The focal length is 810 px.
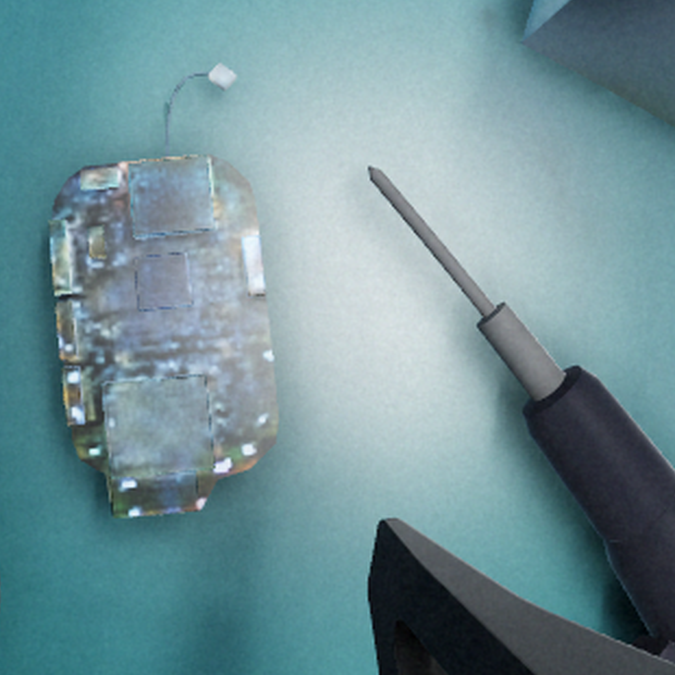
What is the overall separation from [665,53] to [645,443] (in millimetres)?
78

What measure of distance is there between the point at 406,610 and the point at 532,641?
2.8 cm

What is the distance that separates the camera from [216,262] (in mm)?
146

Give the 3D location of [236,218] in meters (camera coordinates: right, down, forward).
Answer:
(-0.019, -0.022, 0.147)

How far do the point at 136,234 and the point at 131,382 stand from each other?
2.7cm

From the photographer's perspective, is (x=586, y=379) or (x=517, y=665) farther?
(x=586, y=379)

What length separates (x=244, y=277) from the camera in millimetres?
148

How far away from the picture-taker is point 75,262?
0.141 metres

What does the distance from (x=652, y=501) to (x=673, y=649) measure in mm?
35

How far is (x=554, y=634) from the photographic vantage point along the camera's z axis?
0.073 m

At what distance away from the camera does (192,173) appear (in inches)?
5.65

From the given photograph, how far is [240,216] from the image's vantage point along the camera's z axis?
0.483 feet

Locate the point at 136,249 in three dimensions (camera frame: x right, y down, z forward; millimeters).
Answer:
(-37, -16, 144)

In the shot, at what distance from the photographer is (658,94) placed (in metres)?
0.169

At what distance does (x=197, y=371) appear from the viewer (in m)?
0.146

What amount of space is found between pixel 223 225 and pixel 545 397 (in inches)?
2.82

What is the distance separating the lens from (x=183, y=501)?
14.5cm

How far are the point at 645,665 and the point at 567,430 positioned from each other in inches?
3.58

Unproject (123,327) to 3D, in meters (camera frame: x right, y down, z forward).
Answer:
(-0.039, -0.001, 0.143)
